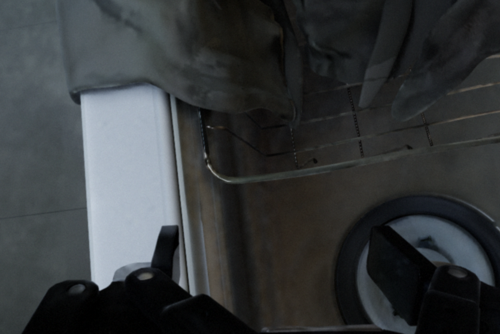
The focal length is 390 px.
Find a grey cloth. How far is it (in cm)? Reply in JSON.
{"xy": [227, 56], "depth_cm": 27.5}
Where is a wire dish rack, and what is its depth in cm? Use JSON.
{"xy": [341, 166], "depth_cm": 24.3}
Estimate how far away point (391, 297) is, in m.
0.145
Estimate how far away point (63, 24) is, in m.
0.256
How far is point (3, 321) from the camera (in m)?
1.104
